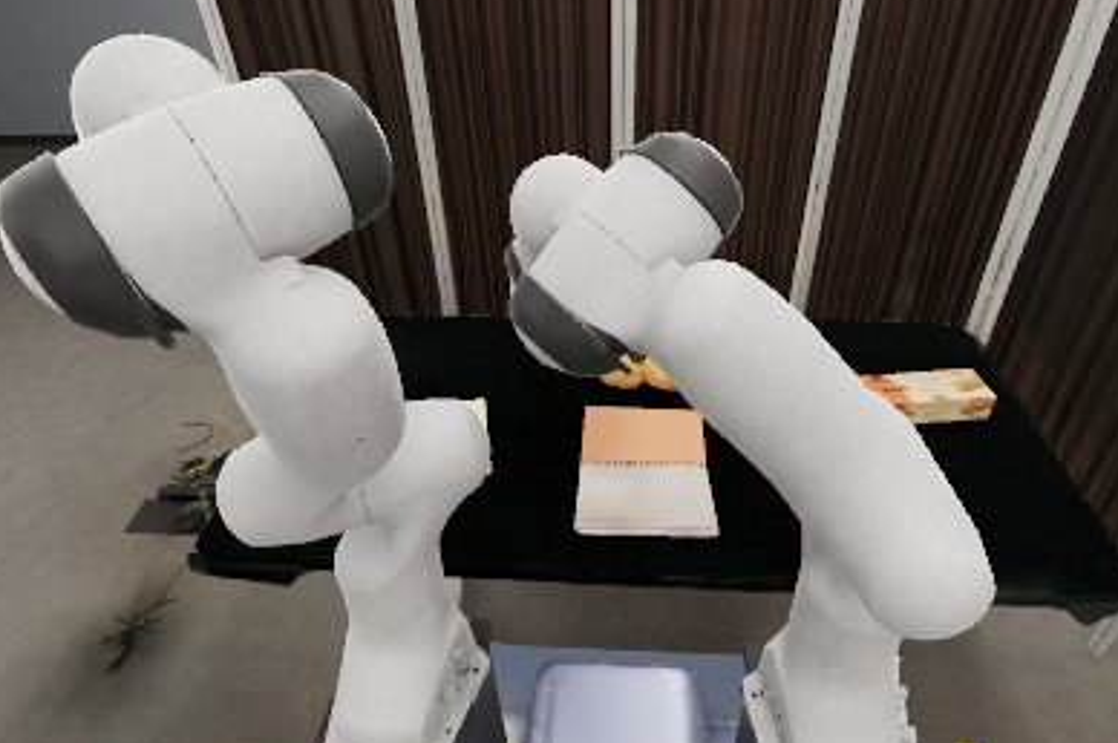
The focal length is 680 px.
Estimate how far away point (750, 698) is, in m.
0.806
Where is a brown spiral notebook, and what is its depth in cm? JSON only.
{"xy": [641, 485], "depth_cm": 111.4}
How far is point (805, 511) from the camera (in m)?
0.557
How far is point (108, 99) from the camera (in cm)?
41.8
